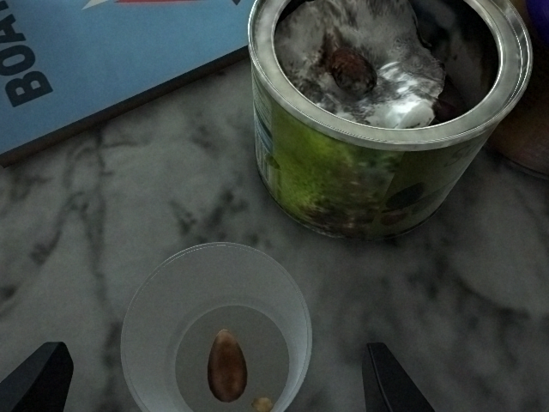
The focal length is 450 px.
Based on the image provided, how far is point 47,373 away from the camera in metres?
0.10

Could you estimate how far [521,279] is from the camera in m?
0.17

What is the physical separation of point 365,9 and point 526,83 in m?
0.07

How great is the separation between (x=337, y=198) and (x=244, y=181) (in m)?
0.05

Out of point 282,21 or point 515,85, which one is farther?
point 282,21

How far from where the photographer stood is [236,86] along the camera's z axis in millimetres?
207

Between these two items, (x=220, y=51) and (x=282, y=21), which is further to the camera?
(x=220, y=51)

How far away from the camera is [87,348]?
0.499 feet

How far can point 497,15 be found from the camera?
14.2 cm

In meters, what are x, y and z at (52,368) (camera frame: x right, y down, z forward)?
(-0.048, 0.036, 0.097)

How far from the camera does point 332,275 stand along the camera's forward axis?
0.17 metres

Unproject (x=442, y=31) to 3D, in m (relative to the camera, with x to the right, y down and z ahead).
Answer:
(0.064, -0.067, 0.170)

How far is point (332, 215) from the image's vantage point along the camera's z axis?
15.7 cm

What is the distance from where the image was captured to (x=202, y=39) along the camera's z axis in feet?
0.69

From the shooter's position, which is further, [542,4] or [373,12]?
[373,12]

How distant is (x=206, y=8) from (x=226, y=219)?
113 mm

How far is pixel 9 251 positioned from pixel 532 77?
20.1 cm
